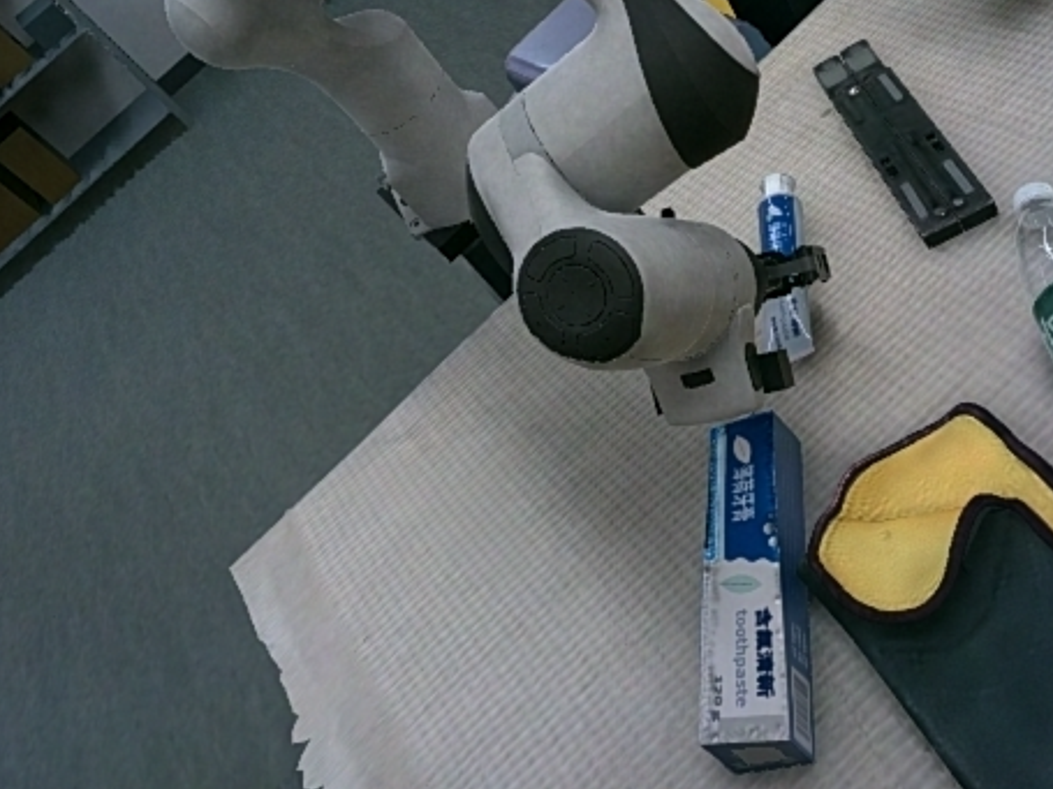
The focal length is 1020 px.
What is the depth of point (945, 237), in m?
0.804
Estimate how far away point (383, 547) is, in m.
0.915
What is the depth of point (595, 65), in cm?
54.8
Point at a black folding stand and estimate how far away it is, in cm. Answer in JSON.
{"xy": [952, 193], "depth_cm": 81.5}
